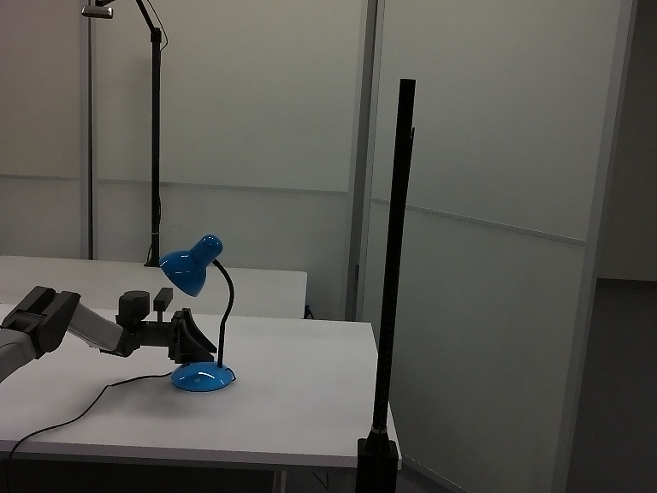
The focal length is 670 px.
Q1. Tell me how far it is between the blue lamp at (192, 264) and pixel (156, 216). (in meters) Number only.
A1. 1.18

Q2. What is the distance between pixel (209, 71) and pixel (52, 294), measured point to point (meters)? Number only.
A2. 1.44

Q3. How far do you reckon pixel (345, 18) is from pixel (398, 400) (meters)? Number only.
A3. 1.46

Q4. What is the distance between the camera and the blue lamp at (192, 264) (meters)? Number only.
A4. 1.43

